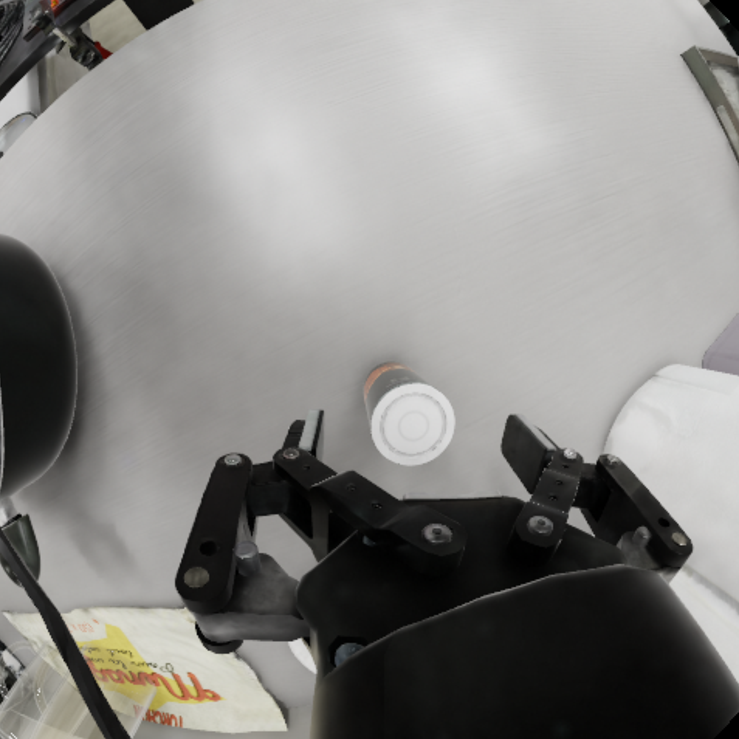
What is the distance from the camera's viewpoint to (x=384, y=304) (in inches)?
9.64

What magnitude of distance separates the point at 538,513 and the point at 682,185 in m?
0.42

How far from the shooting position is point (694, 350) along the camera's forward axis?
0.881 feet

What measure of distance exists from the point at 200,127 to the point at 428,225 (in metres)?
0.20

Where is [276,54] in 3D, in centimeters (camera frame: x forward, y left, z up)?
(20.8, 7.4, 26.4)

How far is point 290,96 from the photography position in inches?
8.51

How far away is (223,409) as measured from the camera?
0.25m

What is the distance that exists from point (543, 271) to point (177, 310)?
0.28 m

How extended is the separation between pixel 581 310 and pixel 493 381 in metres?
0.10

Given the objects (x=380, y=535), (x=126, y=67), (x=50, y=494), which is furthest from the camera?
(x=50, y=494)

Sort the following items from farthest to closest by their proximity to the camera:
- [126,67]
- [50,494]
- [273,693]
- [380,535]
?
1. [273,693]
2. [50,494]
3. [126,67]
4. [380,535]

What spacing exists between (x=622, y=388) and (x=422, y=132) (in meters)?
0.28

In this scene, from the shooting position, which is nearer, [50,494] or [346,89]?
[346,89]

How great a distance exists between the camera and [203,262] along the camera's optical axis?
232 mm

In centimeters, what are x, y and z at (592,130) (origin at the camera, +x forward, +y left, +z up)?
(23.1, -20.9, 21.9)

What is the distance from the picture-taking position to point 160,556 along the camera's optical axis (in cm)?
26.6

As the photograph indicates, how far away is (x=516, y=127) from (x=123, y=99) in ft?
1.15

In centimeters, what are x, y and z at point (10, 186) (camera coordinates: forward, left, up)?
(20.0, 37.9, 19.9)

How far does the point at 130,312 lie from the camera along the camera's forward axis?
0.765 ft

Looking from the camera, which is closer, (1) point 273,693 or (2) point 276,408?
(2) point 276,408

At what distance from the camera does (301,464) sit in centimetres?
10.6

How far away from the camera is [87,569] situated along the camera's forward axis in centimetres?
26.6

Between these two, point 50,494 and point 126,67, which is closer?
point 126,67
